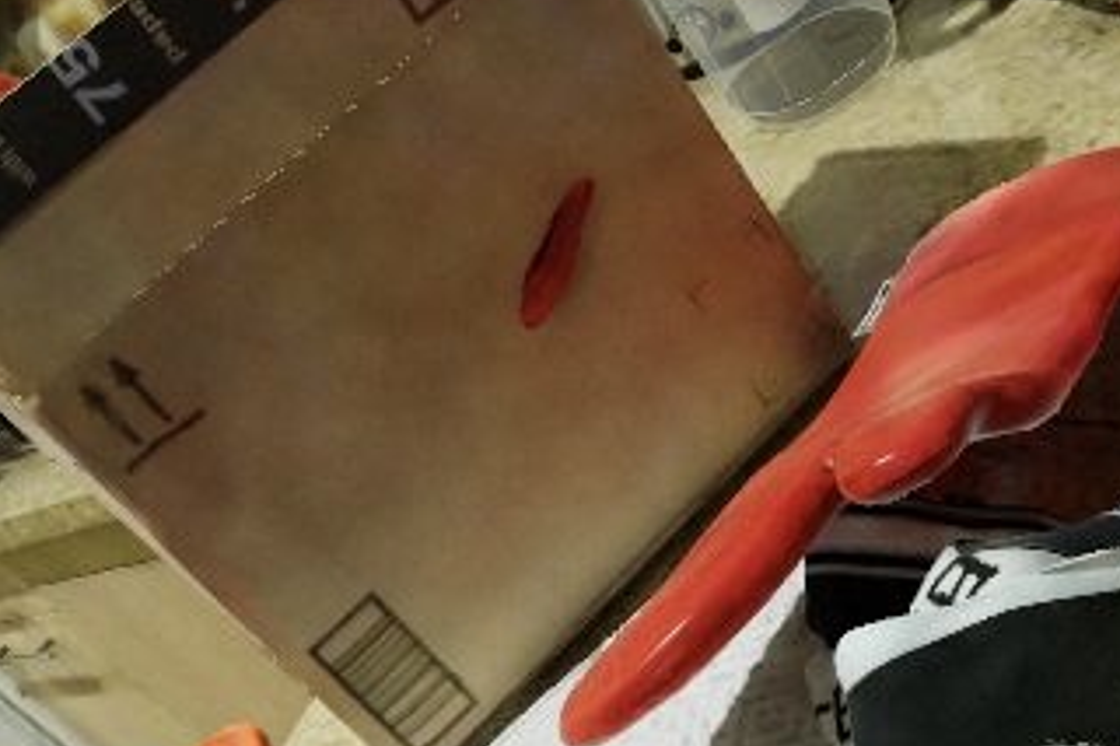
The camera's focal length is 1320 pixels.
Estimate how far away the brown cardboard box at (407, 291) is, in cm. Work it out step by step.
True size ~ 32.5 cm
Edge pixels: (116, 7), (664, 542)
Size in pixels = sqrt((664 - 116)**2 + (542 - 7)**2) = 766 px
Distance from the camera = focal length * true size / size in pixels = 1320 * 32.5 / 766 = 56.0 cm
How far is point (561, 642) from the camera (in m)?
0.628
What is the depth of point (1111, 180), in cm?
56.9
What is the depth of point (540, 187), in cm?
57.9
